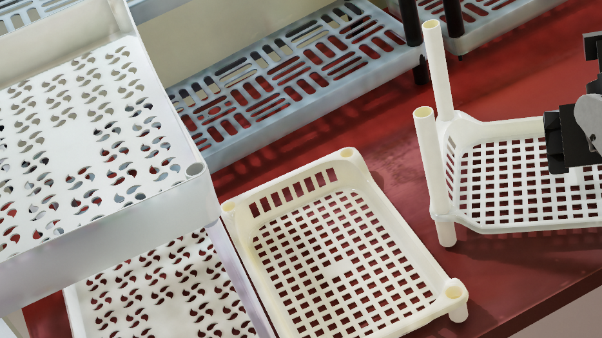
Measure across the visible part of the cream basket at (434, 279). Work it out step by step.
Real size ≈ 18.6 cm
Edges: (261, 300), (411, 229)
Size in pixels = sqrt((411 - 261)^2 + (300 - 229)^2) = 166 px
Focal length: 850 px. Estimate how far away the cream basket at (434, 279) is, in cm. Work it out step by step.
Distance from the camera = focal length * real size / size in pixels = 850 * 18.6 / 166 = 95.2 cm
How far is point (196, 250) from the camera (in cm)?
105.2
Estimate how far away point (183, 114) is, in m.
1.200
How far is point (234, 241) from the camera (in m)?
1.019
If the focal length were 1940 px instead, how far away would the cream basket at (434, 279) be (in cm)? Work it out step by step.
Distance from the camera = focal length * real size / size in pixels = 1940 * 18.6 / 166 = 217.4 cm
